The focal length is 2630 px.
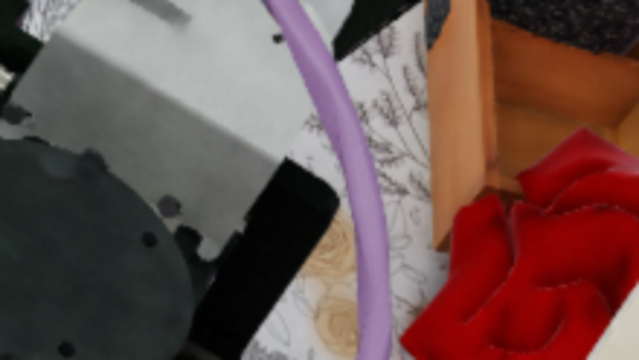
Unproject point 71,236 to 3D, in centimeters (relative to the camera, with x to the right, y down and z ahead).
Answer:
(-4.7, 1.1, 50.3)

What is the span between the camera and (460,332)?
101.3 centimetres

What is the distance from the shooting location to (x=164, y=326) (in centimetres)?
50.1

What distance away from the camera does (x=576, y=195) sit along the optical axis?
101.6cm

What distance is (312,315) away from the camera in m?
1.02

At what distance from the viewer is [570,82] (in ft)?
3.68

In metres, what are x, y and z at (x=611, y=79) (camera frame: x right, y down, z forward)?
(0.125, -0.043, 1.119)

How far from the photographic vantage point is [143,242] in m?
0.51

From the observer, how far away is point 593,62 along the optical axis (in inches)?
43.69

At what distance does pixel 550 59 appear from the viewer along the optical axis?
3.637 ft

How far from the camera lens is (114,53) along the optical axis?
554 millimetres

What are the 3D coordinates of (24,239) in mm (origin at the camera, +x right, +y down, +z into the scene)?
(-56, 11, 496)
